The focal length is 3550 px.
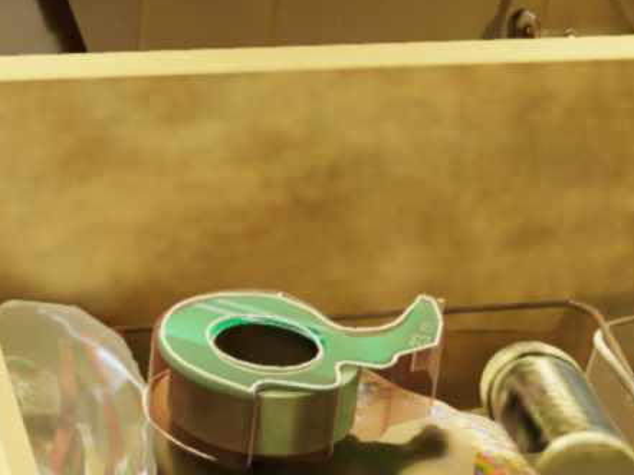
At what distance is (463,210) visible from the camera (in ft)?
3.361

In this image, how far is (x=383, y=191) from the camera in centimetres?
101.4

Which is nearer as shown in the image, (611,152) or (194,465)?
(194,465)

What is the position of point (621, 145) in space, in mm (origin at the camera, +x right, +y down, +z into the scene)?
(88, -27, 1025)

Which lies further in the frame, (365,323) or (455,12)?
(455,12)

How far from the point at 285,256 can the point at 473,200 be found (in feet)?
0.187

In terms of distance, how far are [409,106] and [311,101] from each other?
0.095 feet

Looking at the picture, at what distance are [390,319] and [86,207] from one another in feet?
0.338

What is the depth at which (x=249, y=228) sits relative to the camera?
101.0 cm

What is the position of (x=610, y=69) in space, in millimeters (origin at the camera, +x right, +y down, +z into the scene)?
(84, -48, 1010)

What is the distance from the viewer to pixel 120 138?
0.983 m

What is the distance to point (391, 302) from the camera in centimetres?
103.6

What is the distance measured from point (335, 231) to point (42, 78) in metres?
0.104

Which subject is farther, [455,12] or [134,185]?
[455,12]

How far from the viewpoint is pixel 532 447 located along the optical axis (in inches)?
39.05

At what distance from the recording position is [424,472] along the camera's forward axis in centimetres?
97.2

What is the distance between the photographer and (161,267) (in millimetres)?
1010
